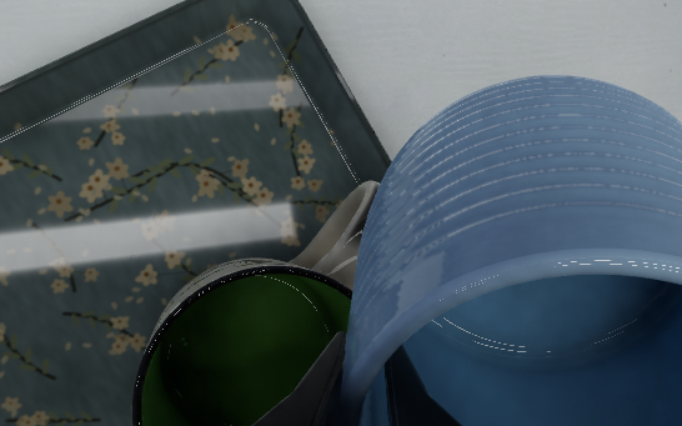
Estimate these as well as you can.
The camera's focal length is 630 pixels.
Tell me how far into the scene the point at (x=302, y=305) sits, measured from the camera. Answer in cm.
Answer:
Maybe 35.5 cm.
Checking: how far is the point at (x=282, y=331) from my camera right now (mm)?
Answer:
Estimated at 352 mm.
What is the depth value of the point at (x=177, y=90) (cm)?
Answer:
It's 35.4 cm away.
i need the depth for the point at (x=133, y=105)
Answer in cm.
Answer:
I'd say 34.8 cm.
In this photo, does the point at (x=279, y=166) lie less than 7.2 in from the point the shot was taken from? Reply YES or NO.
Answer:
NO
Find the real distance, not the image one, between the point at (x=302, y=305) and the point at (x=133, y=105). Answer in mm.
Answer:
It's about 142 mm.
